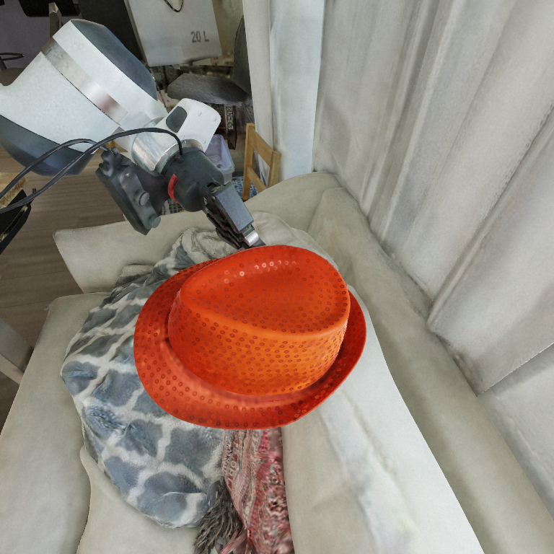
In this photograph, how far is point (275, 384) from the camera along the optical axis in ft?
0.99

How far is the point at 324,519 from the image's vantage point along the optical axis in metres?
0.39

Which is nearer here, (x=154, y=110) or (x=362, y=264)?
(x=154, y=110)

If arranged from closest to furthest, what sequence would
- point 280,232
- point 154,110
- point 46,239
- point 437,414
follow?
point 154,110, point 437,414, point 280,232, point 46,239

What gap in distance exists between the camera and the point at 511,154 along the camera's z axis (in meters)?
0.42

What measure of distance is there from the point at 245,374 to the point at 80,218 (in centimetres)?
203.6

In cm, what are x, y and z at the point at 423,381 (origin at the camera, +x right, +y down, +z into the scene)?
(26.2, 18.7, 54.7)

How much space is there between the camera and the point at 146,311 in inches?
13.58

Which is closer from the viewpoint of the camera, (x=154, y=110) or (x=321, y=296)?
(x=321, y=296)

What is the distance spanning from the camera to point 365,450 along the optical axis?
1.270 feet

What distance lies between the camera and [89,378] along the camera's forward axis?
2.184ft

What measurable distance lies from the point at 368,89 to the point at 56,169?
68.8 centimetres

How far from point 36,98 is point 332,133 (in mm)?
717

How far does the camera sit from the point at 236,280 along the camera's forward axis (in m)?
0.29

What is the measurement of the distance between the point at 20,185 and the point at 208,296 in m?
0.85

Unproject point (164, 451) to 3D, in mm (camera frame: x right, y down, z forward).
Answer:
(-216, 335, 588)

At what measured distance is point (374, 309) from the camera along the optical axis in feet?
2.18
